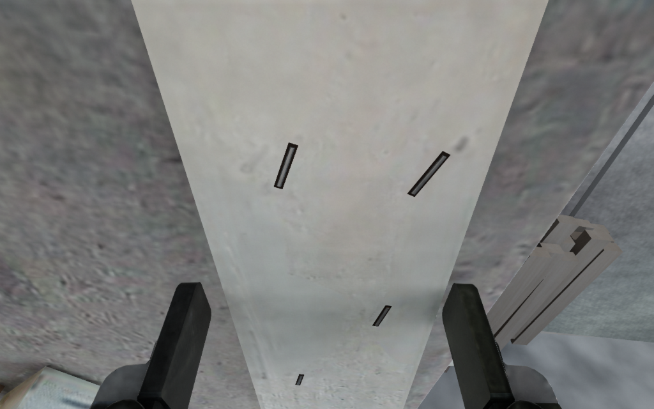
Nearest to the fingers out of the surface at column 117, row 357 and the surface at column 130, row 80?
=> the surface at column 130, row 80
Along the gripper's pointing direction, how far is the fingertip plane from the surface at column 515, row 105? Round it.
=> 2 centimetres
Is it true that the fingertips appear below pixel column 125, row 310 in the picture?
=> no
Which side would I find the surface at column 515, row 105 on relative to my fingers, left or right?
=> right
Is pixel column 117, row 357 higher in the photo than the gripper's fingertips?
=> no
